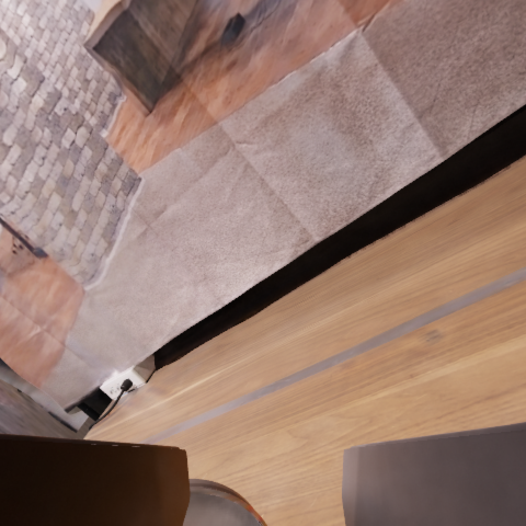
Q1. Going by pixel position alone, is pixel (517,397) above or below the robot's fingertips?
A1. Above

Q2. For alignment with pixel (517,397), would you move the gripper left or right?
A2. Right

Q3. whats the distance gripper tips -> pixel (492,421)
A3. 25 centimetres

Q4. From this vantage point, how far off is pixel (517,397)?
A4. 27 centimetres

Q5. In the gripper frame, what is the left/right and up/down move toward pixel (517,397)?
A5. 16 centimetres right, 11 centimetres down

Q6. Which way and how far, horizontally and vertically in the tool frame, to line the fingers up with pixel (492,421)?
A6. 14 centimetres right, 12 centimetres down

